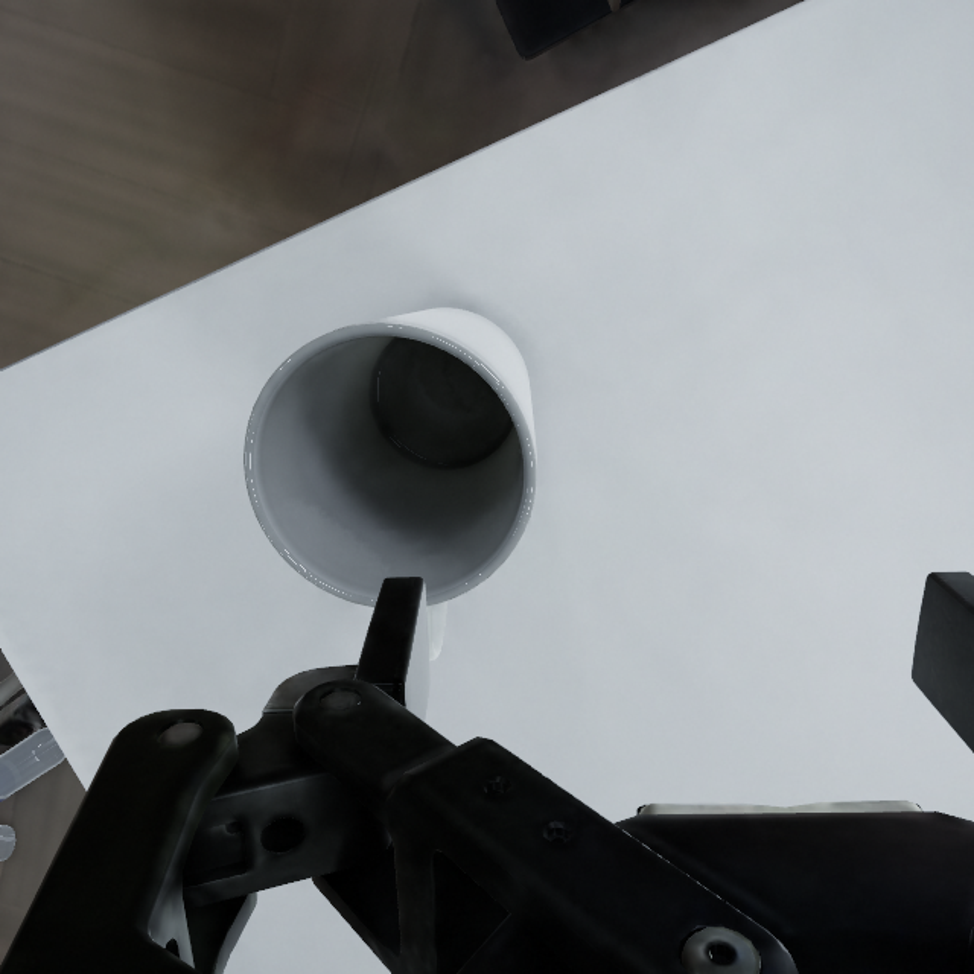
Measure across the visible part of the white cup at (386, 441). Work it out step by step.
Physical size ≈ 8.3 cm
Opposite edges: (277, 369), (523, 533)
Size in the image = √((523 − 277)² + (533 − 369)²) = 296 px
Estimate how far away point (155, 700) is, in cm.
43.7
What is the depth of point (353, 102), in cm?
103.5
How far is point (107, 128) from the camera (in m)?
1.068
